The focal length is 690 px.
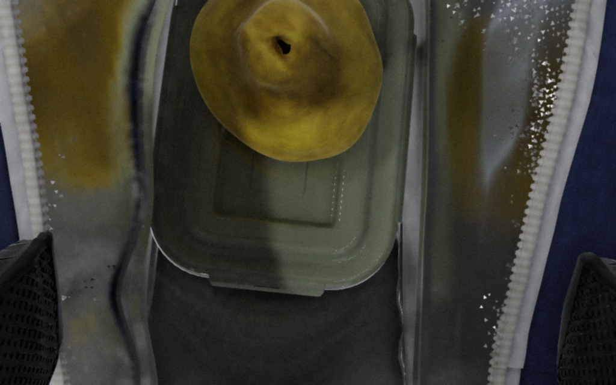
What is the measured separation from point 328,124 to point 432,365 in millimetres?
91

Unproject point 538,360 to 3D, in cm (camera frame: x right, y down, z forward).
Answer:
(4.8, 3.5, 14.3)

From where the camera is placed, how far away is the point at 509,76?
0.22 metres

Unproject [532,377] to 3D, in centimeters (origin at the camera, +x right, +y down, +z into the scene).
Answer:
(4.7, 3.8, 14.4)

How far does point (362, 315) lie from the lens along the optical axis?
337 millimetres

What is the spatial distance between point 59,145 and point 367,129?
12.6 centimetres

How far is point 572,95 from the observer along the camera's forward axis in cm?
13.4

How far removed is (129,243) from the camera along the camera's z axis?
0.800 ft

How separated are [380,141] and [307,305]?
96mm

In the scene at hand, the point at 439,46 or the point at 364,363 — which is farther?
the point at 364,363

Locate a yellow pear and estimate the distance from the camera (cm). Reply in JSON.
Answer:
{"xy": [261, 59], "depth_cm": 19.8}

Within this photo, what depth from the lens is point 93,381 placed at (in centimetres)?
21.6

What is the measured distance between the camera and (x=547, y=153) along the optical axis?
135 mm

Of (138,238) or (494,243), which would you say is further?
(138,238)

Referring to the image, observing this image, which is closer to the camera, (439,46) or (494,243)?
(494,243)

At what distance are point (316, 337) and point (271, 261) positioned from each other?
0.233 ft

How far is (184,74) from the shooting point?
0.947ft

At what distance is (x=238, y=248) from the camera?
0.912 feet
